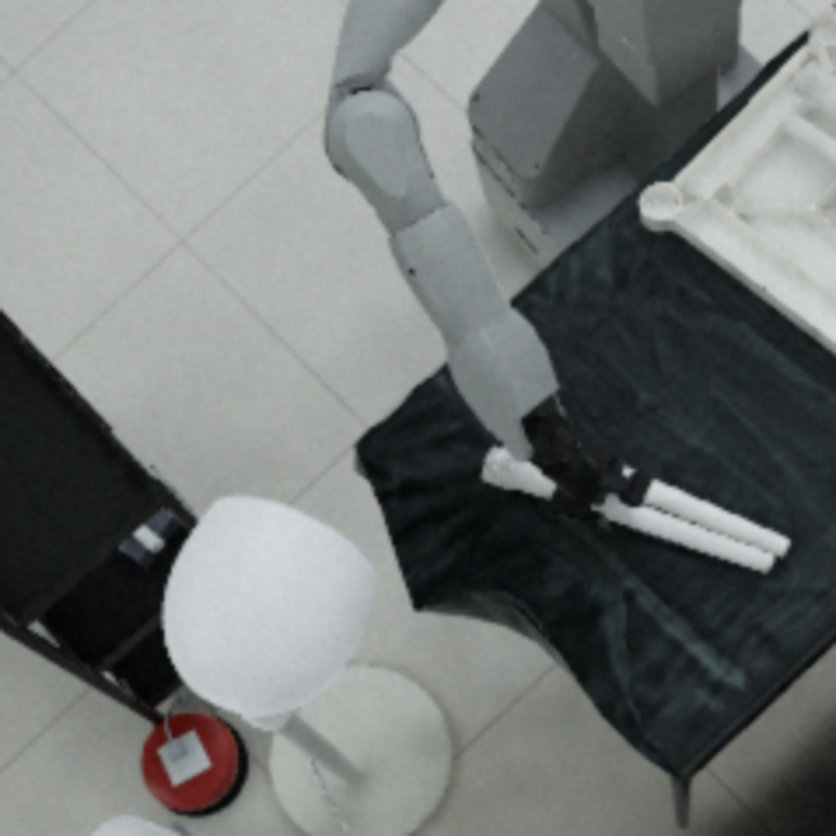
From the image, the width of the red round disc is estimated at 0.7 ft.
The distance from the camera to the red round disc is 10.0 ft.
